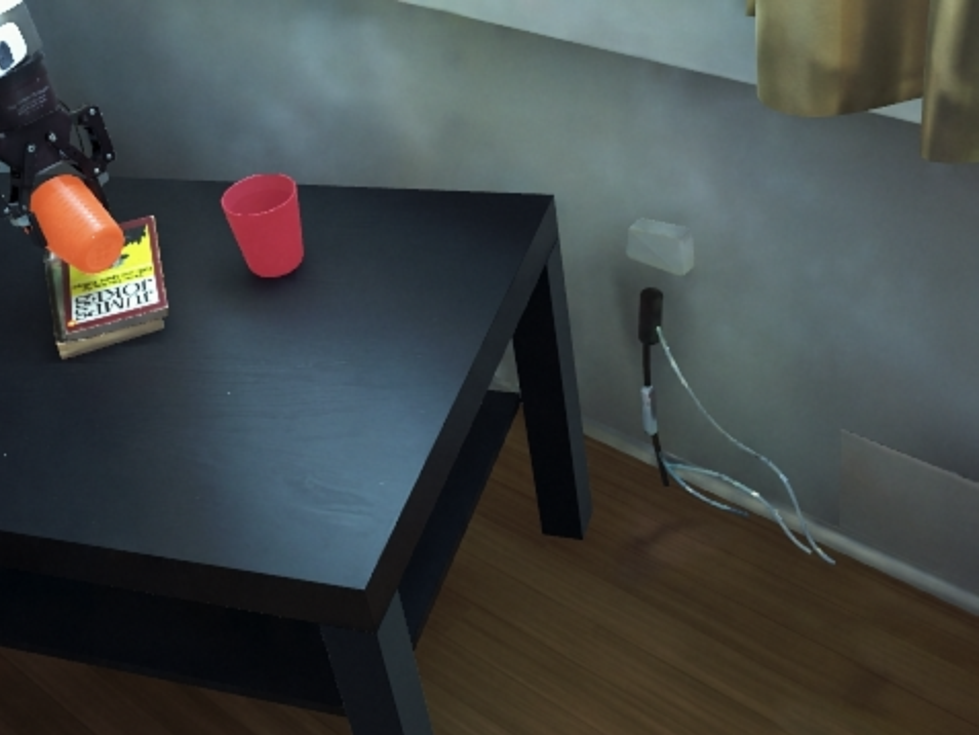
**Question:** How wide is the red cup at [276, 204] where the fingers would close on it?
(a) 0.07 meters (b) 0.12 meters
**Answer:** (a)

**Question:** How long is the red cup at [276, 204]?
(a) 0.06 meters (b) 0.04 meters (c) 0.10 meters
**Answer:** (c)

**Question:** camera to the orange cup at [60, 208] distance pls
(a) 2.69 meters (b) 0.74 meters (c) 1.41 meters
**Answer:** (c)

